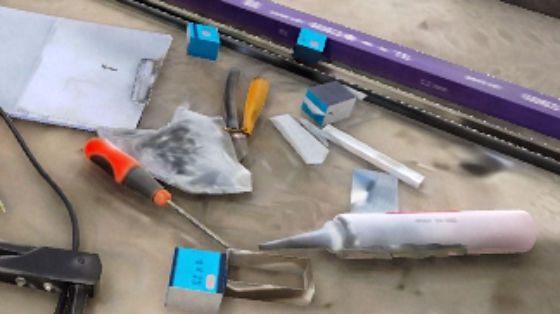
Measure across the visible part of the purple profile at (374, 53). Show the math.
Physical size ≈ 5.5 cm
Edge pixels: (368, 72), (380, 38)
Size in pixels = √((380 - 368)² + (72 - 38)²) = 36 px
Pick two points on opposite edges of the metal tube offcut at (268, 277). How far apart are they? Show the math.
Physical size ≈ 4.9 cm
Edge pixels: (266, 301), (272, 253)
Size in pixels = √((272 - 266)² + (301 - 253)²) = 48 px
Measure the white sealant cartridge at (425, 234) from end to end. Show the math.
Physical size ≈ 27.9 cm
Edge pixels: (281, 238), (535, 232)
Size in pixels = √((535 - 281)² + (238 - 232)²) = 254 px
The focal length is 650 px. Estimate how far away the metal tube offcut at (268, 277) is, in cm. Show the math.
Depth = focal length × physical size / size in pixels = 650 × 4.9 / 48 = 66.4 cm
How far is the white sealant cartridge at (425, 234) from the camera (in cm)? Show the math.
Depth = focal length × physical size / size in pixels = 650 × 27.9 / 254 = 71.4 cm
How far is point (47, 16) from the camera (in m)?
0.935
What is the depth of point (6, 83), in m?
0.817
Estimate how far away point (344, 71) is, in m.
0.924
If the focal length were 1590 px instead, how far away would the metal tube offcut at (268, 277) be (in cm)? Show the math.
Depth = focal length × physical size / size in pixels = 1590 × 4.9 / 48 = 162.3 cm
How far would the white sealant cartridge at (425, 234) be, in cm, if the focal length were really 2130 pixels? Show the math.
Depth = focal length × physical size / size in pixels = 2130 × 27.9 / 254 = 234.0 cm
